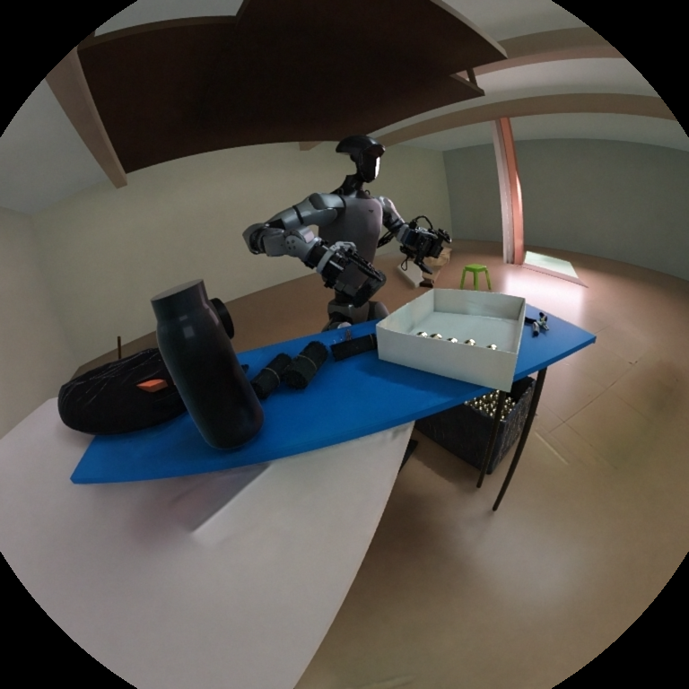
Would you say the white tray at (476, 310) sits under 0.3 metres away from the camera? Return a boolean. false
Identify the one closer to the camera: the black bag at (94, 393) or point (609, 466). the black bag at (94, 393)
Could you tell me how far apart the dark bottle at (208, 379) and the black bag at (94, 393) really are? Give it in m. 0.404 metres
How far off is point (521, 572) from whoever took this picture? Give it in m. 0.565 metres
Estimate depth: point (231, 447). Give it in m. 0.377 metres
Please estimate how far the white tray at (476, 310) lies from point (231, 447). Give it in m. 0.648 metres
